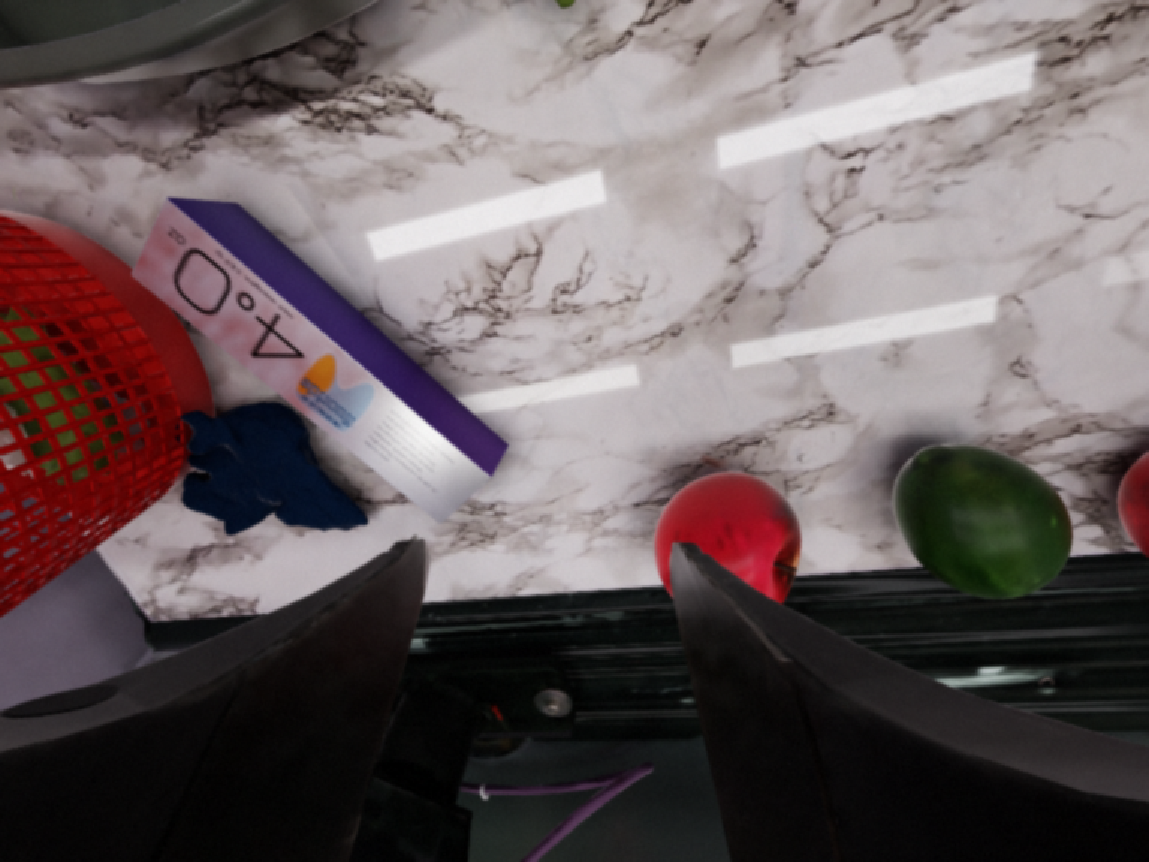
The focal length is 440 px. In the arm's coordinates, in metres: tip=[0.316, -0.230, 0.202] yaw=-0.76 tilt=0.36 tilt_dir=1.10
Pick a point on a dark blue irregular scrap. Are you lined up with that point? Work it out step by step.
Dark blue irregular scrap: pixel (277, 472)
Where the gripper would land: (590, 377)
Offset right in the image ≈ -0.190 m
Offset up in the image ≈ -0.060 m
Image right, in the arm's axes = (cos(yaw), sin(yaw)) = (cos(-0.76), sin(-0.76)) = (0.725, -0.689)
Image up, in the arm's axes = (-sin(yaw), cos(yaw)) = (0.689, 0.725)
Move = offset right * image right + offset up * image up = -0.190 * (0.725, -0.689) + (-0.060) * (0.689, 0.725) = (-0.179, 0.087) m
Goal = tip + move = (0.316, -0.230) + (-0.179, 0.087) = (0.137, -0.143) m
Length of the move = sqrt((-0.179)^2 + 0.087^2) = 0.199 m
Lined up (within 0.02 m)? 0.199 >= 0.02, so no
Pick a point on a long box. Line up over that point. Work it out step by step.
Long box: pixel (234, 265)
Where the gripper would land: (590, 377)
Offset right in the image ≈ -0.160 m
Offset up in the image ≈ 0.061 m
Image right, in the arm's axes = (cos(yaw), sin(yaw)) = (cos(-0.76), sin(-0.76)) = (0.725, -0.689)
Image up, in the arm's axes = (-sin(yaw), cos(yaw)) = (0.689, 0.725)
Move = offset right * image right + offset up * image up = -0.160 * (0.725, -0.689) + 0.061 * (0.689, 0.725) = (-0.074, 0.154) m
Goal = tip + move = (0.316, -0.230) + (-0.074, 0.154) = (0.242, -0.076) m
Length of the move = sqrt((-0.074)^2 + 0.154^2) = 0.171 m
Lined up to begin with (within 0.02 m)? 0.171 >= 0.02, so no
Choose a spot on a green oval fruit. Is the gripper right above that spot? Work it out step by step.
Green oval fruit: pixel (1015, 538)
Where the gripper would land: (590, 377)
Offset right in the image ≈ 0.190 m
Offset up in the image ≈ -0.048 m
Image right, in the arm's axes = (cos(yaw), sin(yaw)) = (cos(-0.76), sin(-0.76)) = (0.725, -0.689)
Image up, in the arm's axes = (-sin(yaw), cos(yaw)) = (0.689, 0.725)
Move = offset right * image right + offset up * image up = 0.190 * (0.725, -0.689) + (-0.048) * (0.689, 0.725) = (0.105, -0.166) m
Goal = tip + move = (0.316, -0.230) + (0.105, -0.166) = (0.421, -0.396) m
Length of the move = sqrt(0.105^2 + (-0.166)^2) = 0.196 m
Lined up (within 0.02 m)? 0.196 >= 0.02, so no
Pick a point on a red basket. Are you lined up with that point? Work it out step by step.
Red basket: pixel (83, 304)
Where the gripper would land: (590, 377)
Offset right in the image ≈ -0.295 m
Offset up in the image ≈ 0.037 m
Image right, in the arm's axes = (cos(yaw), sin(yaw)) = (cos(-0.76), sin(-0.76)) = (0.725, -0.689)
Image up, in the arm's axes = (-sin(yaw), cos(yaw)) = (0.689, 0.725)
Move = offset right * image right + offset up * image up = -0.295 * (0.725, -0.689) + 0.037 * (0.689, 0.725) = (-0.188, 0.230) m
Goal = tip + move = (0.316, -0.230) + (-0.188, 0.230) = (0.128, 0.000) m
Length of the move = sqrt((-0.188)^2 + 0.230^2) = 0.297 m
Lined up (within 0.02 m)? 0.297 >= 0.02, so no
